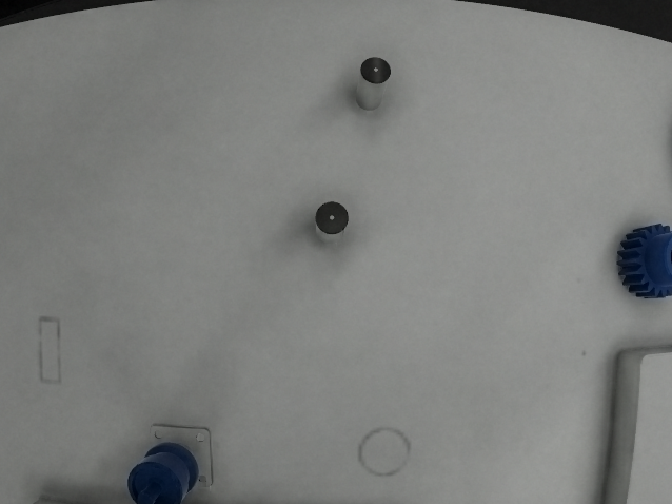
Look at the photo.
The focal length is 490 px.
<question>Measure how much further back the surface at [639, 151] is relative to the blue stepped cylinder at [175, 465]. Report lengths in centimeters.</question>
<answer>3.6</answer>
<question>Estimate the distance that separates the small blue gear at [655, 272] and the surface at [67, 343]. Report lengths in centimeters.</question>
<answer>17.2</answer>
<question>Checking: how far is the surface at [550, 404] from my camera right now (centimeters)?</question>
<answer>12.9</answer>
<question>How far does the surface at [418, 62] sit from the blue stepped cylinder at [175, 465] (centimeters)?</question>
<answer>12.9</answer>
<question>Less than 7 cm between the lens and the small blue gear at [655, 272]? (Y/N)</question>
<answer>N</answer>
<question>how far the surface at [639, 151] from the surface at [252, 136]
Report lengths in centimeters.</question>
<answer>12.5</answer>
<question>Find the real distance, not the image one, between the surface at [550, 404] and the surface at [364, 34]. Report lengths in centimeters.</question>
<answer>12.4</answer>
